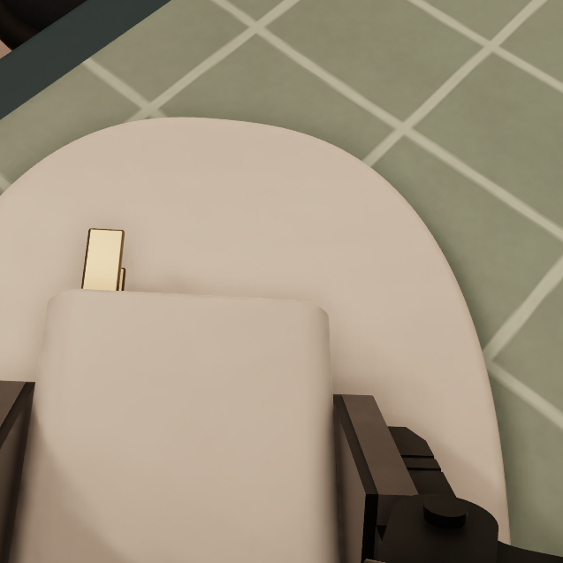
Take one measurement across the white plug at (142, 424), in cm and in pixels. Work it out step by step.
Real size ≈ 4.5 cm
Edge pixels: (29, 424), (334, 424)
Size in the image = 334 - 29 = 305 px
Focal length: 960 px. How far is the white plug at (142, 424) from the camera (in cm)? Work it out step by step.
Depth = focal length × real size / size in the image = 960 × 4.5 / 305 = 14.2 cm
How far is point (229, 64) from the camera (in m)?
0.24
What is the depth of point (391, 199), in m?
0.20
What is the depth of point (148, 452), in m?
0.14
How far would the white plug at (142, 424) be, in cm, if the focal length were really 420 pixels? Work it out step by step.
Depth = focal length × real size / size in the image = 420 × 4.5 / 305 = 6.2 cm
